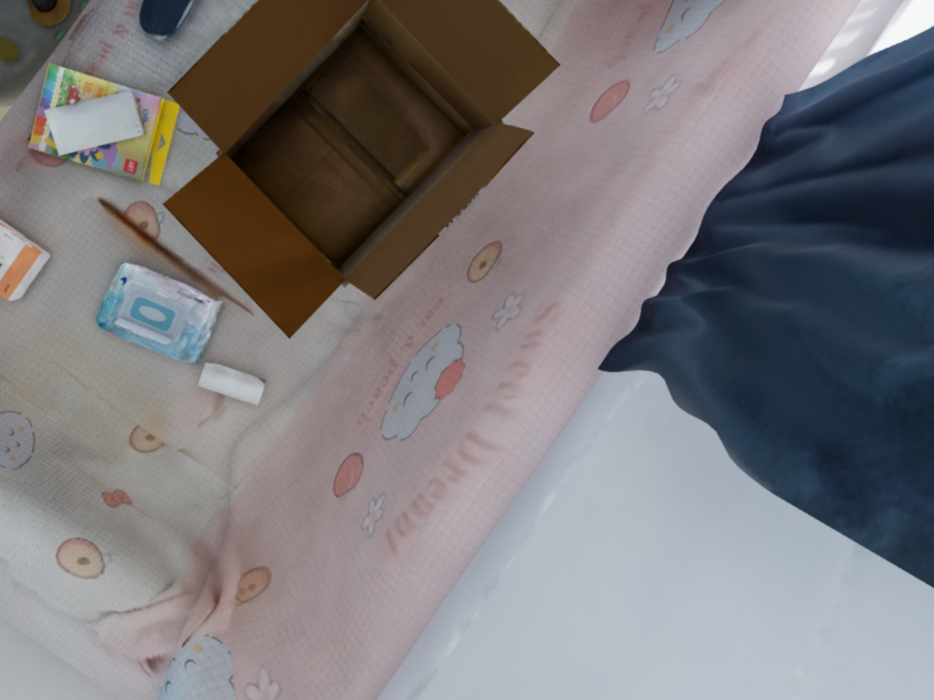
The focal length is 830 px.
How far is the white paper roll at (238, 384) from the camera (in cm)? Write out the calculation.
Real size: about 9.8 cm
Edges: (201, 372), (262, 392)
Apparent size = sqrt((262 - 201)^2 + (392 - 372)^2) = 64 px
Depth = focal length * real size / apparent size = 830 * 9.8 / 64 = 127.1 cm
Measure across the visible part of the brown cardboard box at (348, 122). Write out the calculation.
Real size: about 35.2 cm
Edges: (241, 15), (450, 224)
Apparent size = sqrt((450 - 241)^2 + (224 - 15)^2) = 296 px
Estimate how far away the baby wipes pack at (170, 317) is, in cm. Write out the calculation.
Real size: about 16.6 cm
Edges: (107, 292), (210, 334)
Apparent size = sqrt((210 - 107)^2 + (334 - 292)^2) = 111 px
Depth = focal length * real size / apparent size = 830 * 16.6 / 111 = 124.1 cm
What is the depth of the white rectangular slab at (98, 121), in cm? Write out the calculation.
Real size: about 13.3 cm
Edges: (51, 133), (139, 111)
Apparent size = sqrt((139 - 51)^2 + (133 - 111)^2) = 91 px
Depth = focal length * real size / apparent size = 830 * 13.3 / 91 = 121.3 cm
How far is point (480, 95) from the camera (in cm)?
108.5
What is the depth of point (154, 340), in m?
1.27
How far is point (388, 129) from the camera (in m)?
1.27
